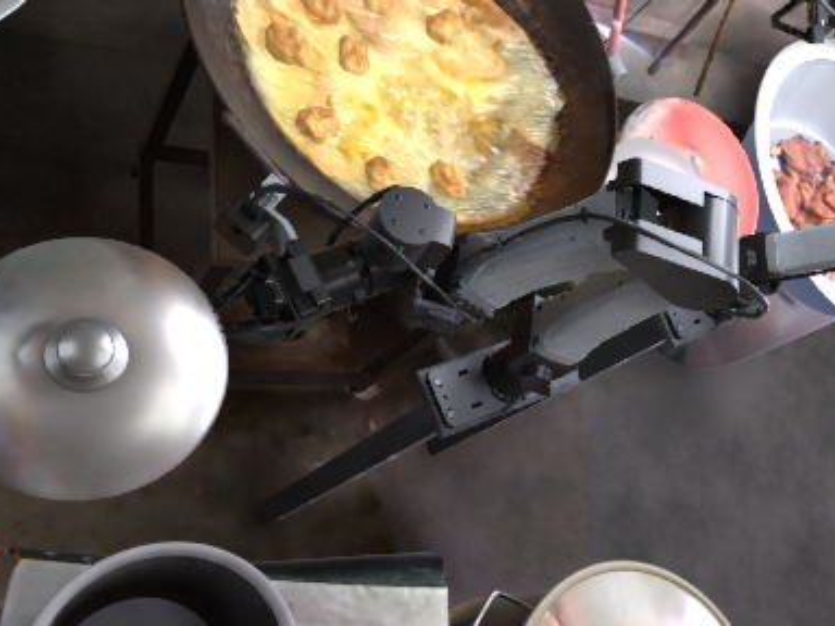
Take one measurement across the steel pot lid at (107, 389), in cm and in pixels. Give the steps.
Physical span ≈ 20.9 cm
Opposite edges: (107, 239), (107, 497)
Span in pixels = 497 − 239 = 258 px
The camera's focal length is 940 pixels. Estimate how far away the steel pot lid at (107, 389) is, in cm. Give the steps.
Distance = focal length × physical span / span in pixels = 940 × 20.9 / 258 = 76.1 cm
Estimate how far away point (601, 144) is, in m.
1.424
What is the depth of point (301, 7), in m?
1.295
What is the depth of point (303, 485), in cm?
161.8
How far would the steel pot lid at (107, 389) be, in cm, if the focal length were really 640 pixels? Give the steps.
Distance = focal length × physical span / span in pixels = 640 × 20.9 / 258 = 51.8 cm
